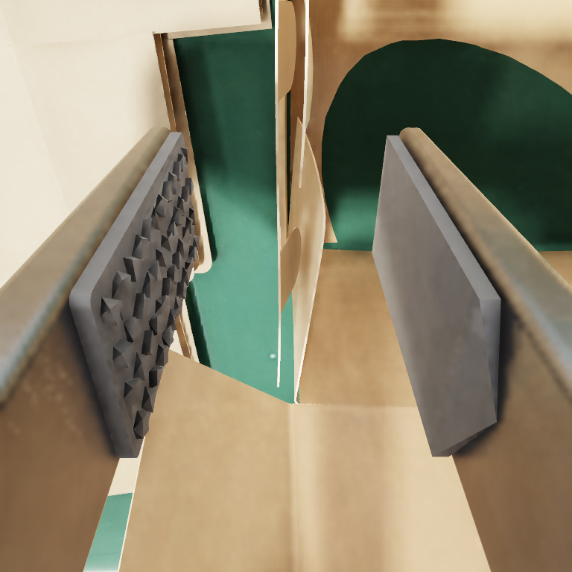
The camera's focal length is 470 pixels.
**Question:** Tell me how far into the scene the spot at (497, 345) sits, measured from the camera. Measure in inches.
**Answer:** About 1.7 inches.

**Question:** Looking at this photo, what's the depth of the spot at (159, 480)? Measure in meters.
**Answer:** About 0.092 meters.

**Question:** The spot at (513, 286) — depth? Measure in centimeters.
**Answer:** About 4.4 centimeters.

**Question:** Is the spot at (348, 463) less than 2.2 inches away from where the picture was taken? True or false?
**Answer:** False.

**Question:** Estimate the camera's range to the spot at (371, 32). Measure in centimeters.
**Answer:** About 16.6 centimeters.

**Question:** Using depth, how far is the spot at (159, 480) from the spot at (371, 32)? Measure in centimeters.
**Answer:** About 15.6 centimeters.

